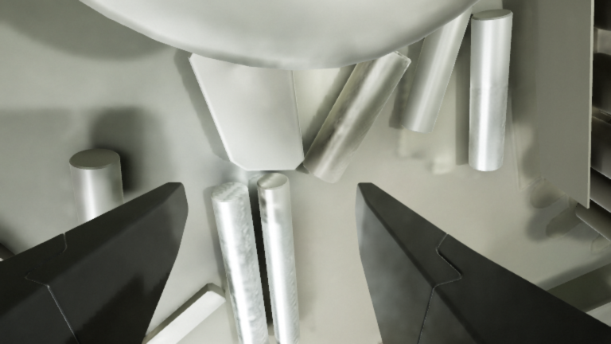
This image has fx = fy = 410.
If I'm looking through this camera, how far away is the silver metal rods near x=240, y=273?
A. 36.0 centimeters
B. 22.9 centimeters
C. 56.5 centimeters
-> A
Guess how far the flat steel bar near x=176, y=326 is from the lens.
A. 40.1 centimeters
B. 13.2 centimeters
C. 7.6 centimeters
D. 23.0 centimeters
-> A
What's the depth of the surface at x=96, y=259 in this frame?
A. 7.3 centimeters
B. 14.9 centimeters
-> A
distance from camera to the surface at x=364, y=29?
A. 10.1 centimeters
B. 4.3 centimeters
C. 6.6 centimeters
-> A
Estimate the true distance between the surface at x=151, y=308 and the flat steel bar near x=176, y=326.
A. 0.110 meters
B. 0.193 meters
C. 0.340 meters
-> C
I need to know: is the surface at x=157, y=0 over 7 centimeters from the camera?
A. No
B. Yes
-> B
